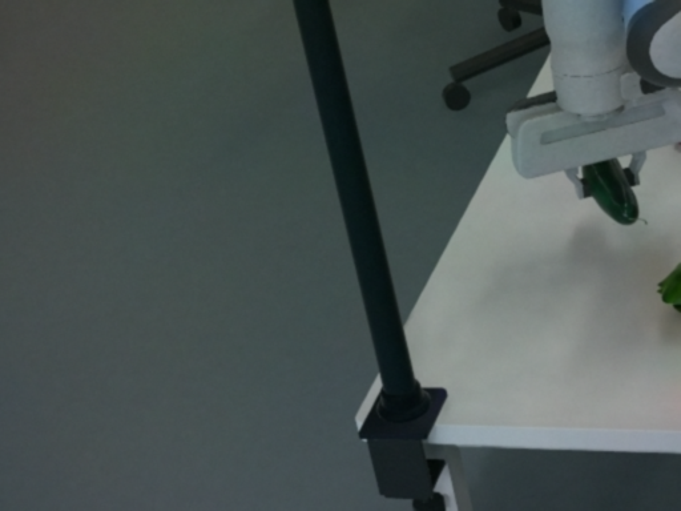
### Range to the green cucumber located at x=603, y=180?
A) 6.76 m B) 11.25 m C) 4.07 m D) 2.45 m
D) 2.45 m

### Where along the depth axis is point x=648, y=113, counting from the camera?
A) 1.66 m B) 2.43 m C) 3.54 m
B) 2.43 m

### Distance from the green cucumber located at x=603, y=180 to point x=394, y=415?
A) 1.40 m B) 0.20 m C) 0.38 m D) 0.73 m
C) 0.38 m

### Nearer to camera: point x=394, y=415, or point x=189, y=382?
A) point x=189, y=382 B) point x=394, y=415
B) point x=394, y=415

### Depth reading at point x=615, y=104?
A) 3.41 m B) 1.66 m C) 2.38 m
C) 2.38 m

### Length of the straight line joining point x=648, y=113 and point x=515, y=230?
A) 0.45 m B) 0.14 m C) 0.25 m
C) 0.25 m

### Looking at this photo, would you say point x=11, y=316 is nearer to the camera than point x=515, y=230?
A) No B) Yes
A) No

